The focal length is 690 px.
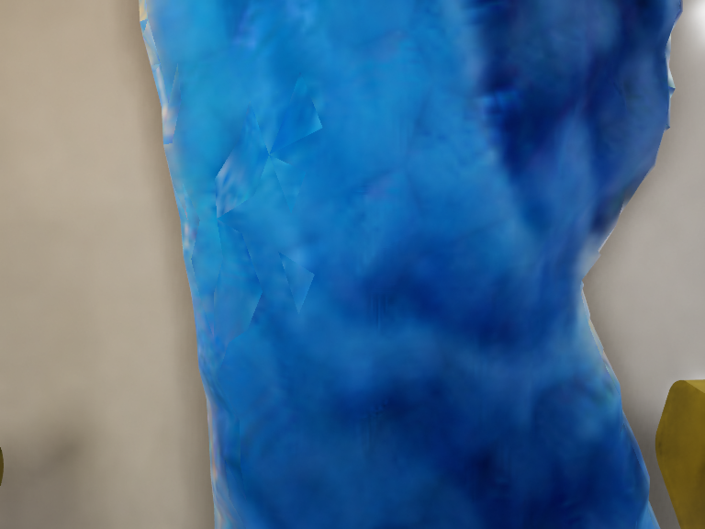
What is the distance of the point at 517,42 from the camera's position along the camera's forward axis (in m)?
0.095

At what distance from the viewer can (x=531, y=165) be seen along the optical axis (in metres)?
0.096

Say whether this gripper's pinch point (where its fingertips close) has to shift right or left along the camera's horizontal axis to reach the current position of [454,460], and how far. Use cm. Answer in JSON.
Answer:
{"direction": "right", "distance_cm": 1.8}

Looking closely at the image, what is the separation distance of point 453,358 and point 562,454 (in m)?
0.024

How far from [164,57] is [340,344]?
0.050m

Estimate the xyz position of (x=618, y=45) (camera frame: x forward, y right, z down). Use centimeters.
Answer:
(10.5, 4.0, -3.3)

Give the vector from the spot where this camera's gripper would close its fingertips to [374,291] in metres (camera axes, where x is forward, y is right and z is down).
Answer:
(0.000, 0.006, -0.018)

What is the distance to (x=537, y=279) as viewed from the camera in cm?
10.3

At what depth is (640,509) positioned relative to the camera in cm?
11.1

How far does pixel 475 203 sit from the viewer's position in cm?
9.4

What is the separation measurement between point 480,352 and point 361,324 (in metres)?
0.019

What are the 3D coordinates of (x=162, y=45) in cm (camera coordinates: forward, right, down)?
(10.2, -2.8, -3.2)

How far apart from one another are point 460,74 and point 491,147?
0.011 m

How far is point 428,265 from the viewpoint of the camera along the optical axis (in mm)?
98

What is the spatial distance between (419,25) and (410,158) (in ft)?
0.062

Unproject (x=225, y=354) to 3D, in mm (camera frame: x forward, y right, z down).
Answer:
(103, -19, 13)

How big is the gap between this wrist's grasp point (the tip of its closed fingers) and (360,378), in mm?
7

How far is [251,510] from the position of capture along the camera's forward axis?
4.09 inches

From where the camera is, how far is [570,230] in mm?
109

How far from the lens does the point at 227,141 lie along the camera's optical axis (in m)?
0.104

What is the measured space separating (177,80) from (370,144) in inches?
1.36
